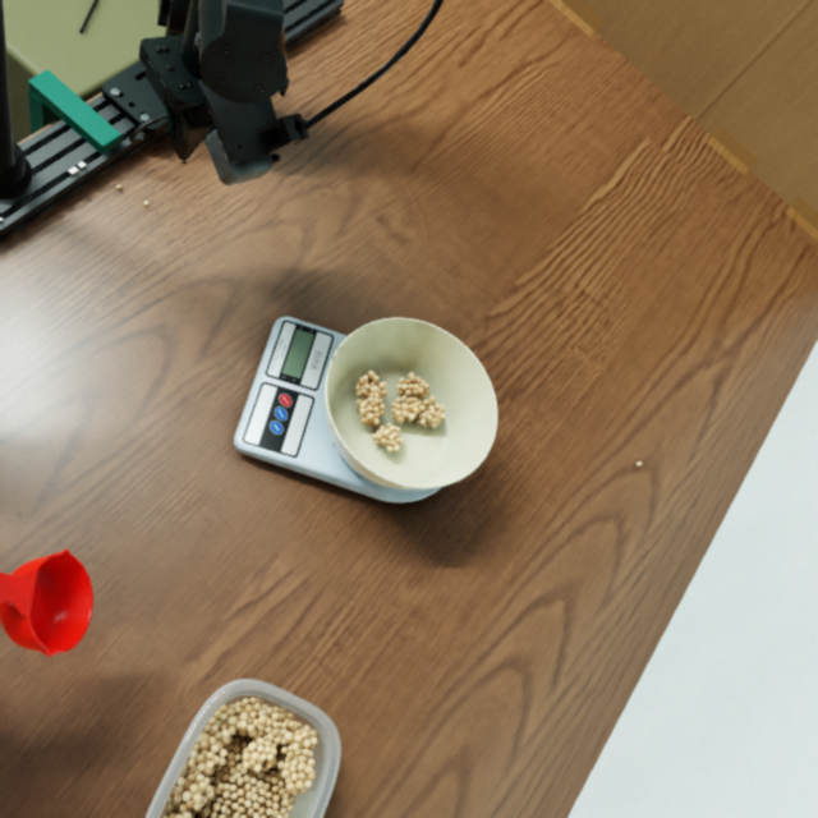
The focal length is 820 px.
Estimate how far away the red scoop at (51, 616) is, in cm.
53.8
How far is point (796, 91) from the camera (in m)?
1.111
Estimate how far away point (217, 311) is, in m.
0.823
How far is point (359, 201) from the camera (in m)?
0.938
